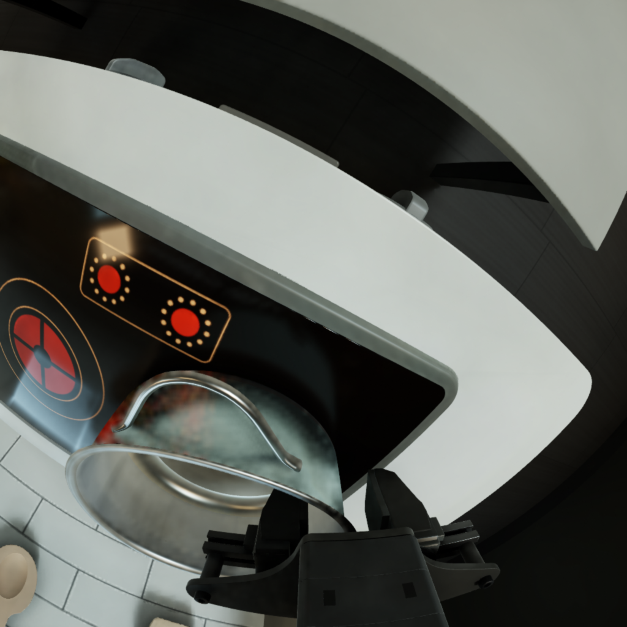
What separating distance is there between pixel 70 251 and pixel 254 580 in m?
0.135

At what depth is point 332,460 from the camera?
11.3 cm

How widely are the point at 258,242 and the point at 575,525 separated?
2066 mm

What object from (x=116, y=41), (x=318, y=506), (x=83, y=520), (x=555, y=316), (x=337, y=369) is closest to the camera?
(x=318, y=506)

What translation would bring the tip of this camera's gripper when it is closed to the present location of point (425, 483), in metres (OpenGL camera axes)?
(0.059, -0.026, -0.037)

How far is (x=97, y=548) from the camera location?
138 mm

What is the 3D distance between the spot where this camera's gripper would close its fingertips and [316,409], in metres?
0.039

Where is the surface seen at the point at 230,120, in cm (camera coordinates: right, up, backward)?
(-2.7, 6.3, -8.4)

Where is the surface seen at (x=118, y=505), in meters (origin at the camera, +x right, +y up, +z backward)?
(-0.098, -0.097, -0.112)

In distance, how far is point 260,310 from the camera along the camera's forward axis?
4.29 inches

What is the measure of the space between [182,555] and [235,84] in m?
0.726

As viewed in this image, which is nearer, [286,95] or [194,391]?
[194,391]

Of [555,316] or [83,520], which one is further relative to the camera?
[555,316]

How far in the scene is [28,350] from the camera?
119 mm

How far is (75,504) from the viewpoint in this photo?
15.4cm

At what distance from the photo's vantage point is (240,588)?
2.41 inches

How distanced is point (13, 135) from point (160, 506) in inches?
8.17

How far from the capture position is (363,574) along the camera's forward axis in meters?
0.047

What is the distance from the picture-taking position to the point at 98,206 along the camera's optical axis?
0.298 feet

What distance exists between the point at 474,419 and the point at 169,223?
16.5 centimetres

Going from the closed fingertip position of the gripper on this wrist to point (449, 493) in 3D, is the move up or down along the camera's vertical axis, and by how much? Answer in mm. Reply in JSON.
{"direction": "down", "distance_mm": 42}

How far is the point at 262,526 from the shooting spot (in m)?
0.085

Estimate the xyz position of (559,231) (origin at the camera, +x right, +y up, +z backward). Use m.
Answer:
(0.663, 0.220, -0.623)

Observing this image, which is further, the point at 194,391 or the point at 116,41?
the point at 116,41

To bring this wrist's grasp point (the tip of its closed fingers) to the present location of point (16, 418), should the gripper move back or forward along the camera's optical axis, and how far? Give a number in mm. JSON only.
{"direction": "forward", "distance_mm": 27}

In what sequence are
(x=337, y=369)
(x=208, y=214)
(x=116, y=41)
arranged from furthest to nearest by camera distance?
(x=116, y=41)
(x=337, y=369)
(x=208, y=214)

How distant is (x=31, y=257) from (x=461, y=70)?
29.7 centimetres
